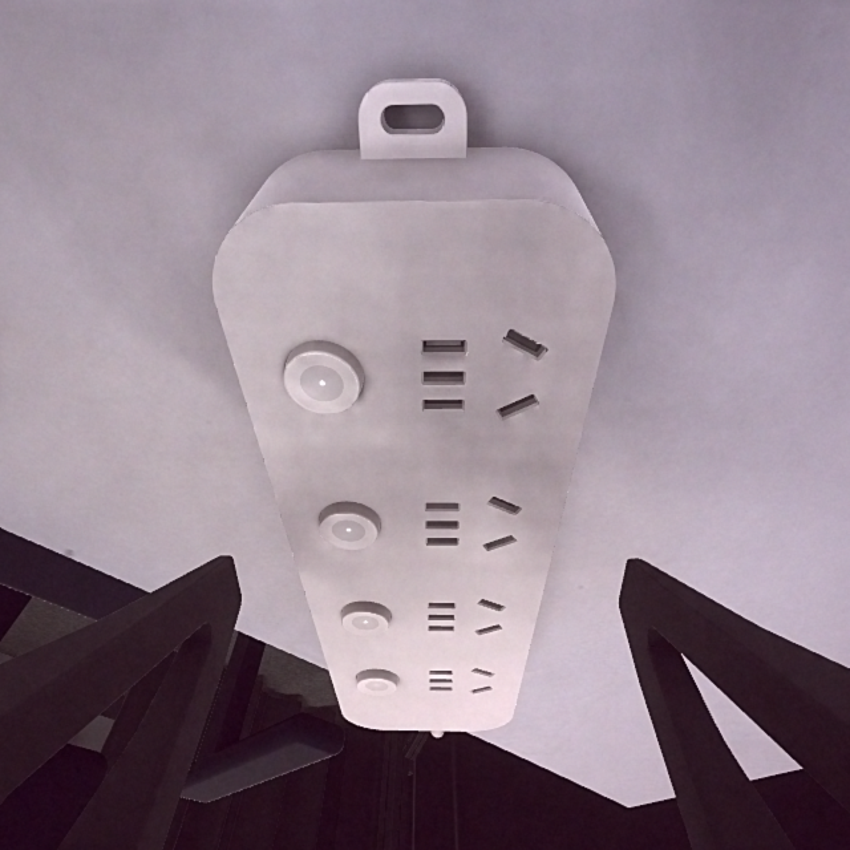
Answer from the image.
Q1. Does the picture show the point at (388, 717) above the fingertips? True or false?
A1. False.

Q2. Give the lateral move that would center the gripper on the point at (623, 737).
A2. About 11 centimeters right, I think.

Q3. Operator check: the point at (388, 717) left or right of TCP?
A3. Looks like left.

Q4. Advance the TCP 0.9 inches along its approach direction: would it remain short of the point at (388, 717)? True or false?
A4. true

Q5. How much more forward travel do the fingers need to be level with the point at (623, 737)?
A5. Approximately 9 centimeters.

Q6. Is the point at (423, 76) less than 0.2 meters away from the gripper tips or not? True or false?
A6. true

